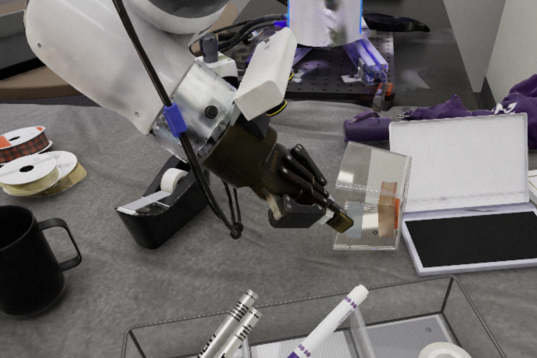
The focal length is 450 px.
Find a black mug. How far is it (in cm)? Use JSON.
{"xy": [22, 277], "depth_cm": 47.2}
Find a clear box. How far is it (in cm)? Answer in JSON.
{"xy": [369, 178], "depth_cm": 49.4}
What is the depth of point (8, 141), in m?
0.771
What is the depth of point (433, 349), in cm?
44.1
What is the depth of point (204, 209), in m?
0.651
